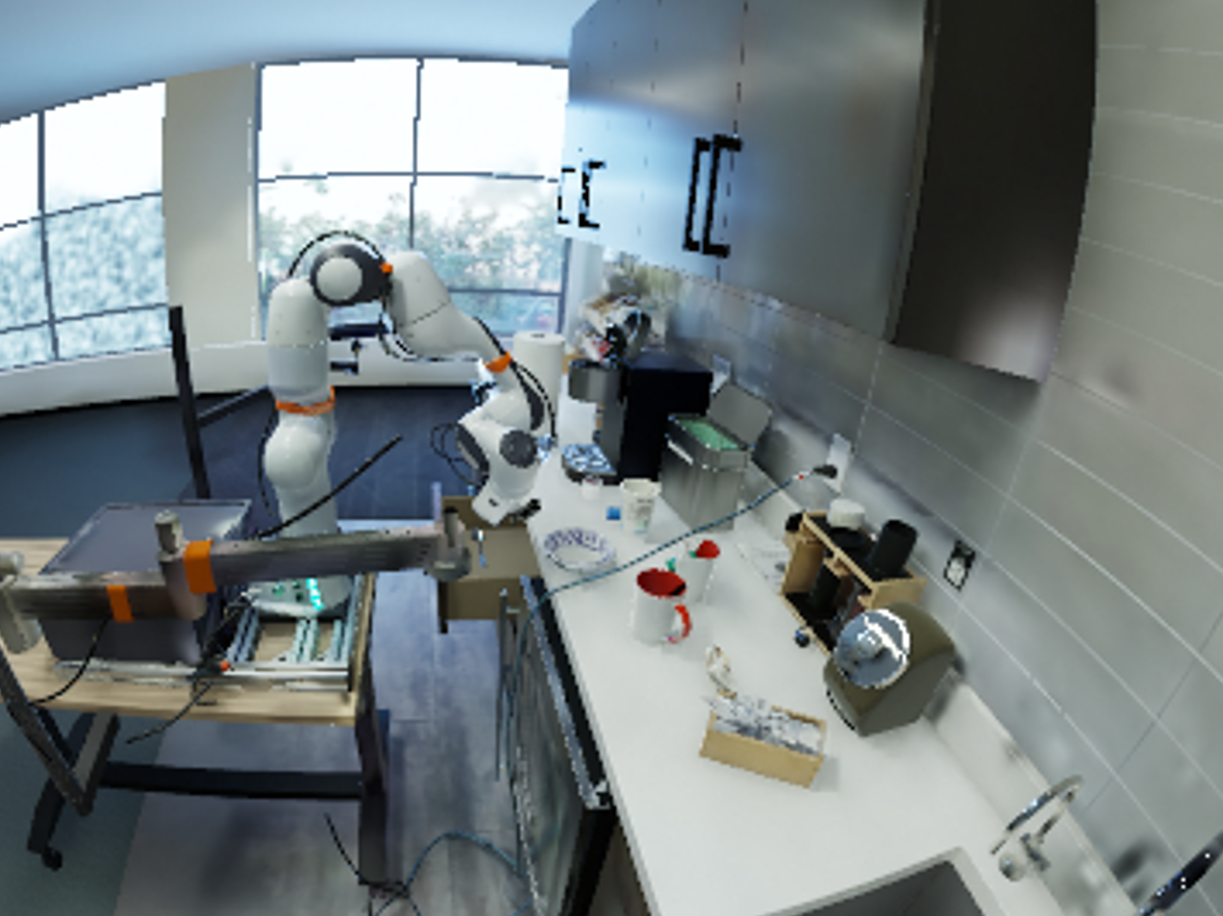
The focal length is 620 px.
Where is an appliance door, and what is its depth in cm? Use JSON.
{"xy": [570, 872], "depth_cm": 95.0}
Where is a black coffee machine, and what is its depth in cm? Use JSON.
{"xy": [645, 401], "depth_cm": 150.5}
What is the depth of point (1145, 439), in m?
0.51
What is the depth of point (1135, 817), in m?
0.50
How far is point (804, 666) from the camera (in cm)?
104.1
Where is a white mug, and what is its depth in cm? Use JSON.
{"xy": [652, 631], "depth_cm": 105.1}
